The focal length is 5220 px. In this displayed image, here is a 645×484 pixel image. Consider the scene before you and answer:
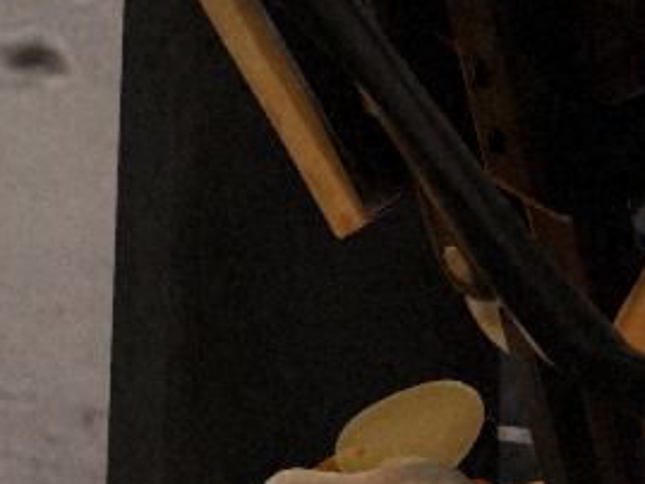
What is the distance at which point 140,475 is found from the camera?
73.2cm

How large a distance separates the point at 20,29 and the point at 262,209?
0.08 metres

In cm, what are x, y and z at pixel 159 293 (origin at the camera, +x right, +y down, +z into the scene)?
(-2.3, 0.7, 72.8)

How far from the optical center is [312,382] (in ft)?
2.47

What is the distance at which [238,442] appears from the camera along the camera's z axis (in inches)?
29.19

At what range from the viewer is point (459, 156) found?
1.368ft

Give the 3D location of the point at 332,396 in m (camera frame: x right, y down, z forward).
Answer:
(0.001, 0.022, 0.757)

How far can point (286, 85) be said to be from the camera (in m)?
0.62

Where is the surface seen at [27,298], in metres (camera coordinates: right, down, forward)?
(-0.046, 0.009, 0.809)

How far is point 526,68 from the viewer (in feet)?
1.87

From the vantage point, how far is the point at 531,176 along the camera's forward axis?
579 millimetres

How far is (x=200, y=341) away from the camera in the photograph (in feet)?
2.40

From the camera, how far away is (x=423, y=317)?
2.535 ft
